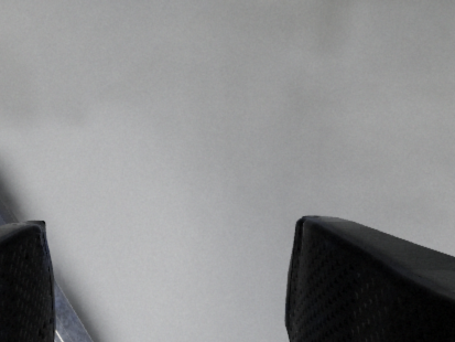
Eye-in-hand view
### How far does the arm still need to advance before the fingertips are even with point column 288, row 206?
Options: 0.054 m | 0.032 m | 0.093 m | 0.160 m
0.093 m

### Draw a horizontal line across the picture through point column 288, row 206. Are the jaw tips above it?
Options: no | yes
no

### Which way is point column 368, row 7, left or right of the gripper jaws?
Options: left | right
right

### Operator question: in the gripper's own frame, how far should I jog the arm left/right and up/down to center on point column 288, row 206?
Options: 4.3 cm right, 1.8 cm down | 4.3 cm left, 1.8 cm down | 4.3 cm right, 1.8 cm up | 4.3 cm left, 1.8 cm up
4.3 cm right, 1.8 cm down

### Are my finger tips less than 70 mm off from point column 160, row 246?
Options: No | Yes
No

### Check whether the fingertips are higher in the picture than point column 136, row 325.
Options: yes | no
yes

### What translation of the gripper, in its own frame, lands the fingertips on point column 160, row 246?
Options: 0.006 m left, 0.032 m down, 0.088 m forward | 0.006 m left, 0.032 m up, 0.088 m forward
0.006 m left, 0.032 m down, 0.088 m forward

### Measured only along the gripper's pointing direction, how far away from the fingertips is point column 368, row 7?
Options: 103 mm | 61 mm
103 mm

